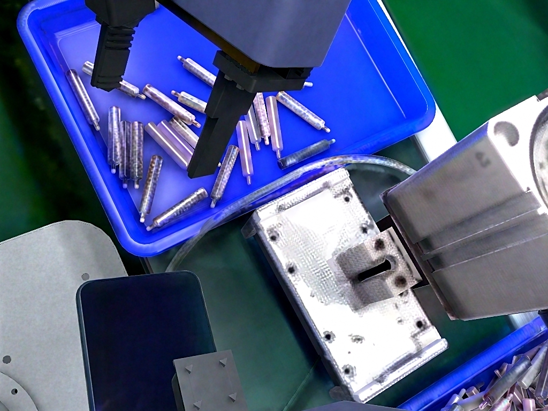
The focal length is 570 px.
Query: How far into the scene is the white fixture @ (341, 281), counting from the camera?
A. 48 cm
B. 32 cm
C. 22 cm
Result: A. 48 cm
Query: How much deeper does the pale pink cylinder @ (248, 173) sit in the image than the spot at (433, 238)?
A. 16 cm
B. 25 cm
Result: B. 25 cm
Query: With the spot at (284, 147) as zero, what's the depth of the spot at (1, 197)?
A. 68 cm
B. 120 cm
Result: A. 68 cm
Query: Measure how far the white fixture @ (341, 281) and the pale pink cylinder @ (248, 173) are from each other.
A. 7 cm
B. 14 cm
Result: B. 14 cm
Query: Please tell me the depth of the spot at (381, 101) as seen from the camera.
A. 19 cm
B. 11 cm
C. 61 cm
D. 34 cm
Result: C. 61 cm
Query: How far off is the spot at (89, 199) from whoever took this picture?
A. 130 cm
B. 86 cm
Result: A. 130 cm
